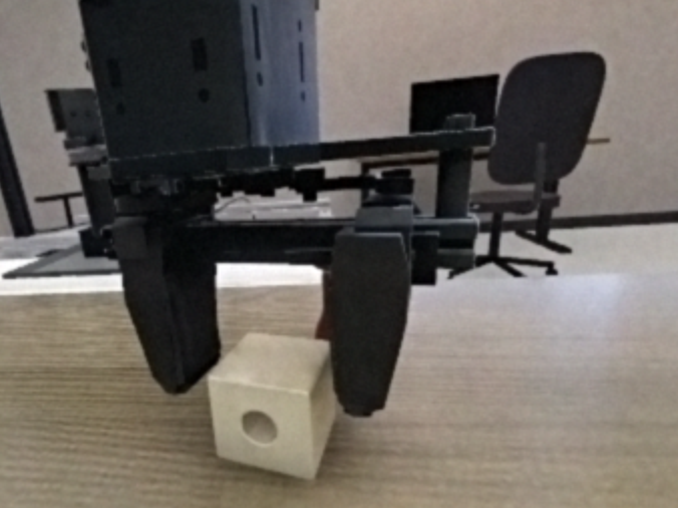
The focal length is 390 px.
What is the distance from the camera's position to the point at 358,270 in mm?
81

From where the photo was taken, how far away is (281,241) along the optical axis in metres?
0.097

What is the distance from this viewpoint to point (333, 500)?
0.095 metres

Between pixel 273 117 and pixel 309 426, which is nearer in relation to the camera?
pixel 273 117

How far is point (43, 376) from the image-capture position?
0.142 meters

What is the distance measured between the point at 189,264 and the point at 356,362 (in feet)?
0.178

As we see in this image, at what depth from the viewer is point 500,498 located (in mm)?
101

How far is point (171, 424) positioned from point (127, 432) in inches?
0.58

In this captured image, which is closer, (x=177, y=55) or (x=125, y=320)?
(x=177, y=55)

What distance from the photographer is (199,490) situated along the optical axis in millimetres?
93

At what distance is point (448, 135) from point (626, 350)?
0.147m

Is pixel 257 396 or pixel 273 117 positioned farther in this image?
pixel 257 396

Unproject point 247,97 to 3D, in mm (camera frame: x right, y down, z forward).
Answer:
(-15, -23, 59)

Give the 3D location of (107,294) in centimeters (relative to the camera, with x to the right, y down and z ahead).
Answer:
(-17.0, 2.9, 24.5)

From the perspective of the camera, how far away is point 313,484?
99 mm

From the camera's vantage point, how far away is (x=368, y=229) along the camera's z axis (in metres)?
0.081

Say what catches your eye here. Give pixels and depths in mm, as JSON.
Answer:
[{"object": "light wooden cube", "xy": [285, 398], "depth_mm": 95}]

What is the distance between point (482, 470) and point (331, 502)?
42 millimetres
